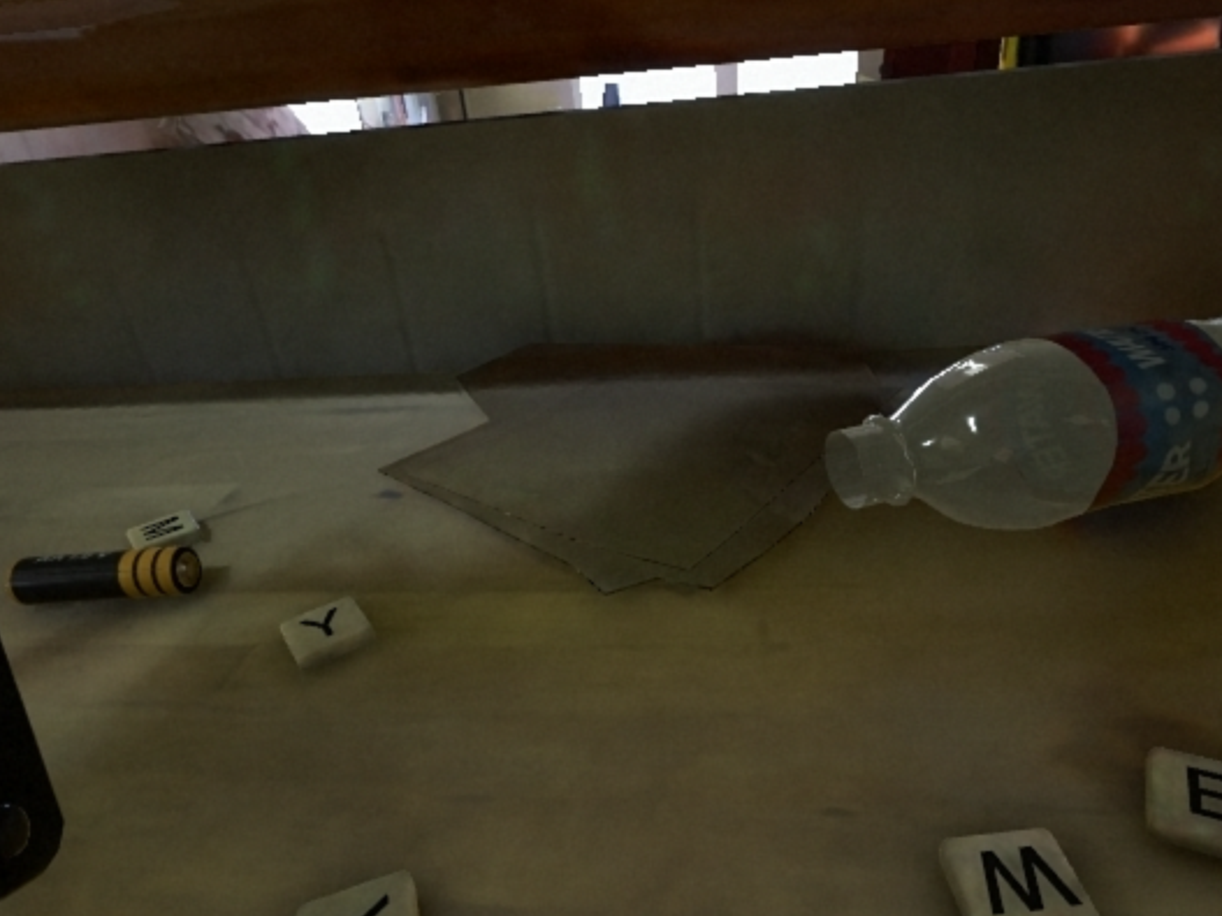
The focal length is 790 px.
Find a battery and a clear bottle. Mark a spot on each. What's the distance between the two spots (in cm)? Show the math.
Battery: pixel (149, 576), depth: about 22.1 cm
Clear bottle: pixel (965, 427), depth: about 19.9 cm
Offset across the image: about 22.4 cm
Depth offset = 22.1 - 19.9 = 2.2 cm
Distance = sqrt(offset across the image^2 + depth offset^2) = sqrt(22.4^2 + 2.2^2) = 22.5 cm
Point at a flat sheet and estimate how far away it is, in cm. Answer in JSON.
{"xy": [578, 444], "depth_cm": 29.2}
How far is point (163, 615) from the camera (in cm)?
22.2
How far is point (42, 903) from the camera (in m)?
0.144
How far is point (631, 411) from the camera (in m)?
0.314
